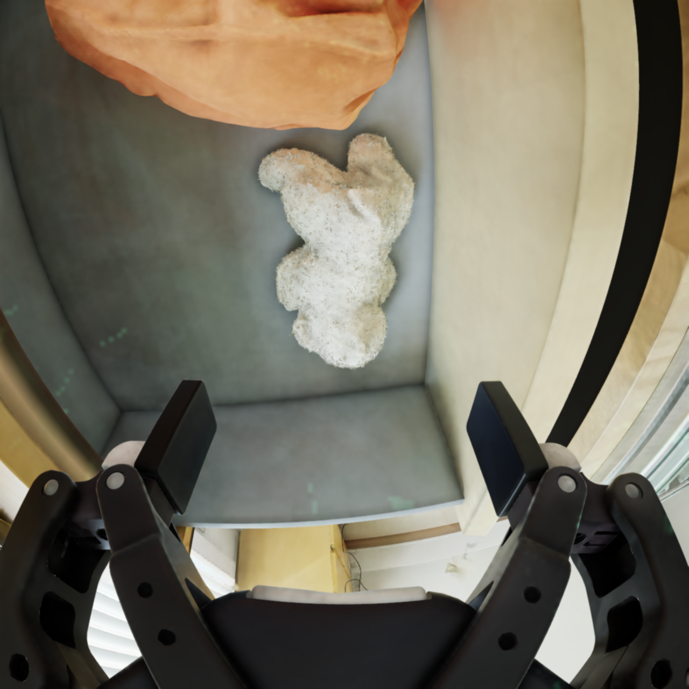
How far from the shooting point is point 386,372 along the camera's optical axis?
0.374m

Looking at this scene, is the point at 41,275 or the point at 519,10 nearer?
the point at 519,10

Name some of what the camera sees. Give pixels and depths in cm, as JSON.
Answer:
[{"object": "white teddy bear", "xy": [326, 216], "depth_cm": 20.2}]

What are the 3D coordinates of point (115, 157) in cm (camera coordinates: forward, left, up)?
(21.0, 19.7, 16.0)

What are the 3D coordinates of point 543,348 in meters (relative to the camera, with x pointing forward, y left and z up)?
(0.139, -0.093, -0.002)

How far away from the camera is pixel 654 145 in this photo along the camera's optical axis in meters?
0.113

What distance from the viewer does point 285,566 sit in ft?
4.201

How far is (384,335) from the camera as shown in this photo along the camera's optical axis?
271mm

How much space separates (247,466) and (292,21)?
34.2 centimetres

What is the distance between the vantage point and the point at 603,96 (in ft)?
0.228

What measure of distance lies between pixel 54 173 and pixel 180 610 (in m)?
0.360

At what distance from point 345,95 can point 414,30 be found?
0.161 meters

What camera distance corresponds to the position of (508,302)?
0.169 meters

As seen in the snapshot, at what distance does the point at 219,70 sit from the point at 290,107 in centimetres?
3.8

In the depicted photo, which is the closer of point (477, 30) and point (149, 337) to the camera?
point (477, 30)

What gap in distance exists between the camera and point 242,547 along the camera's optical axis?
4.460ft

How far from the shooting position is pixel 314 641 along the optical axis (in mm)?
37

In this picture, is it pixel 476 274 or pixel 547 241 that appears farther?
pixel 476 274
